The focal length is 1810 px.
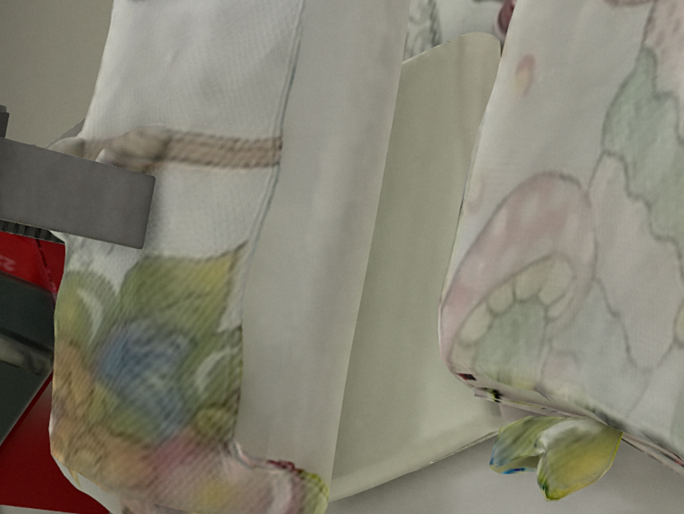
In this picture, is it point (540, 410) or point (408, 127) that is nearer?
point (540, 410)

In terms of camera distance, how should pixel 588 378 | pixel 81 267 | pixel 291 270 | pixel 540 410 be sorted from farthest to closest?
pixel 81 267, pixel 291 270, pixel 540 410, pixel 588 378

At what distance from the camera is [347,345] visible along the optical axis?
0.563 meters

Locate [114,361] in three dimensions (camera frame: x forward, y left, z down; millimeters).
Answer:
(577, 73, 33)

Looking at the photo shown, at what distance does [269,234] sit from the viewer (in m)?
0.561

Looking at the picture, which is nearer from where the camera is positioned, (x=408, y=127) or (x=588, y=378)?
(x=588, y=378)

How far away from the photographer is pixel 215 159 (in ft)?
1.860

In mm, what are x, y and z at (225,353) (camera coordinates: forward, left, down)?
(561, 36, 30)

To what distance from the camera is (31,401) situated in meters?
0.742

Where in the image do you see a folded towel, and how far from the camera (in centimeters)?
[191,70], 57.7 centimeters

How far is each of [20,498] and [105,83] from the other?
25.0 centimetres

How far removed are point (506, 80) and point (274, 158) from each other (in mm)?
85

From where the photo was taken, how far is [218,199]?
0.566 m

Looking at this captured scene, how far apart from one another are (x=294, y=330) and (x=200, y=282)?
0.035 meters

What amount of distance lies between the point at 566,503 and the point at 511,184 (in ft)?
0.312

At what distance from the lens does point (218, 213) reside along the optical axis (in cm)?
56.6

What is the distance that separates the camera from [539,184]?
1.623 feet

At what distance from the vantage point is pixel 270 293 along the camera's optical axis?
1.833ft
